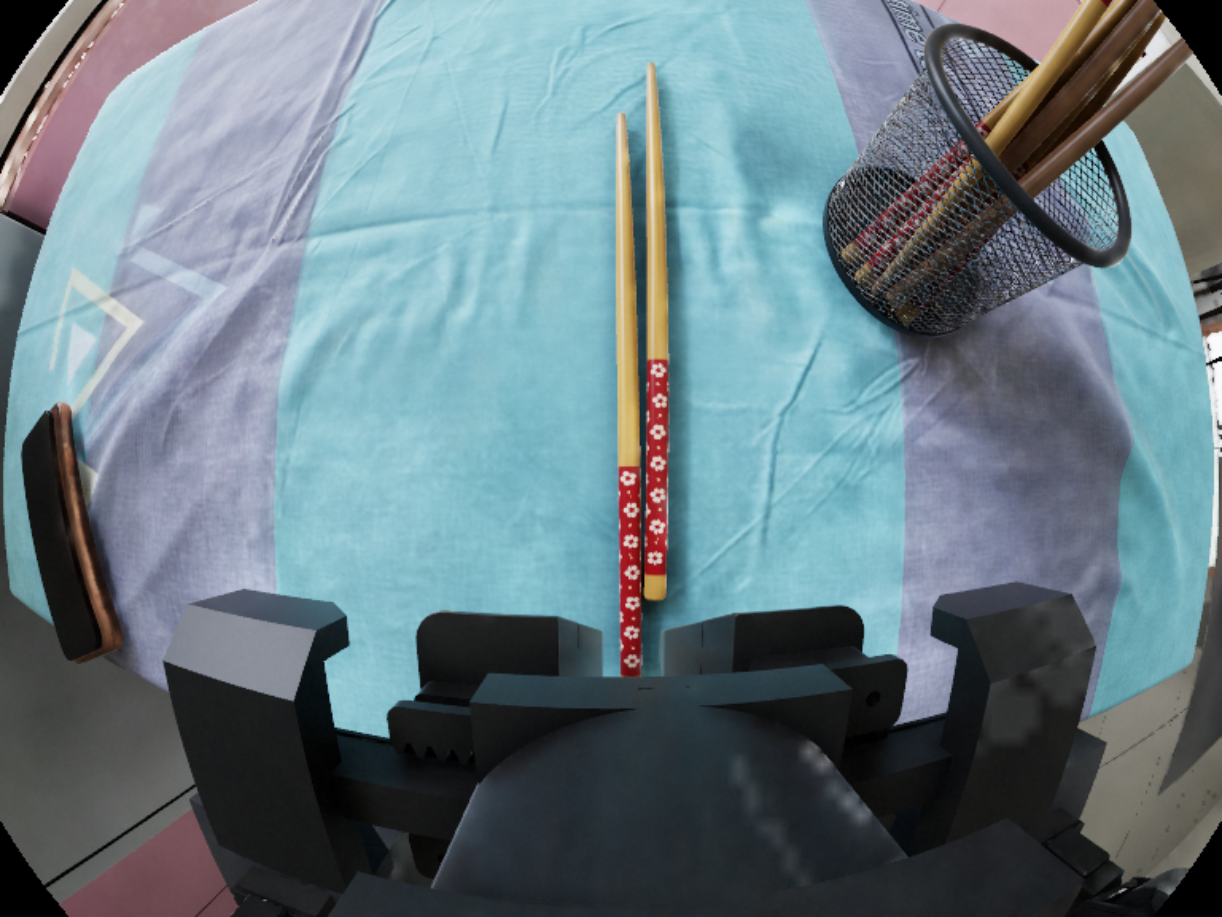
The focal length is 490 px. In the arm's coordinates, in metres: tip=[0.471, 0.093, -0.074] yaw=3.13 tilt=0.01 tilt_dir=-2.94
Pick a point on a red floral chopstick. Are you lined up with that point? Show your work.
Red floral chopstick: at (627, 604)
Going straight down, the gripper lands at: (630, 637)
Error right in the image ≈ -0.001 m
Error up in the image ≈ 0.012 m
Image right, in the arm's axes = (cos(yaw), sin(yaw)) = (cos(3.13), sin(3.13)) = (-1.000, 0.012)
Image up, in the arm's axes = (-sin(yaw), cos(yaw)) = (-0.012, -1.000)
Move = error right * image right + error up * image up = -0.001 * (-1.000, 0.012) + 0.012 * (-0.012, -1.000) = (0.001, -0.012) m
New position = tip + move = (0.471, 0.093) + (0.001, -0.012) = (0.472, 0.081) m
Distance to move = sqrt(0.001^2 + (-0.012)^2) = 0.012 m
Lined up (within 0.02 m)? 0.012 < 0.02, so yes
